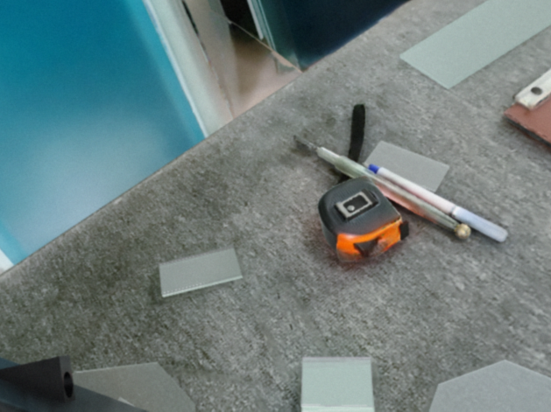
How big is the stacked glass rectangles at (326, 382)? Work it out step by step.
Real span ~ 5.0 cm
Opposite edges: (301, 382), (372, 382)
Apparent span = 372 - 301 = 71 px
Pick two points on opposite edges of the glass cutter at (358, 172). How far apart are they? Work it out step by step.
Real span ~ 19.4 cm
Opposite edges: (293, 136), (469, 234)
Apparent span = sqrt((469 - 293)**2 + (234 - 136)**2) = 201 px
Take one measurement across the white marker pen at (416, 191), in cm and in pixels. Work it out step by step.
Real span ~ 14.2 cm
Opposite edges: (361, 163), (506, 237)
Apparent span = sqrt((506 - 361)**2 + (237 - 163)**2) = 163 px
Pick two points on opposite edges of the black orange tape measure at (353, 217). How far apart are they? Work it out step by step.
Real span ~ 7.0 cm
Opposite edges: (329, 189), (384, 252)
Apparent span = sqrt((384 - 329)**2 + (252 - 189)**2) = 84 px
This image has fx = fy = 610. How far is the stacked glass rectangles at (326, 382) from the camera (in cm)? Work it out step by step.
Distance = focal length * real span / apparent span = 610 * 5.0 / 71 = 43.0 cm
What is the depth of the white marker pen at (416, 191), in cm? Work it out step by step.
Distance = focal length * real span / apparent span = 610 * 14.2 / 163 = 53.1 cm
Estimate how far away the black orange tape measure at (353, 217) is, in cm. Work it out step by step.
Distance = focal length * real span / apparent span = 610 * 7.0 / 84 = 50.8 cm
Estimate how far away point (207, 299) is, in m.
0.53
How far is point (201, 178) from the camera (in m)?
0.62
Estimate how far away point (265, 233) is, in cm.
56.1
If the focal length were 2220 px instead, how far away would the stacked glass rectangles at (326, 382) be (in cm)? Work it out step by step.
Distance = focal length * real span / apparent span = 2220 * 5.0 / 71 = 156.3 cm
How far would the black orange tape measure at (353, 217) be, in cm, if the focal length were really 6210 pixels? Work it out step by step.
Distance = focal length * real span / apparent span = 6210 * 7.0 / 84 = 517.5 cm
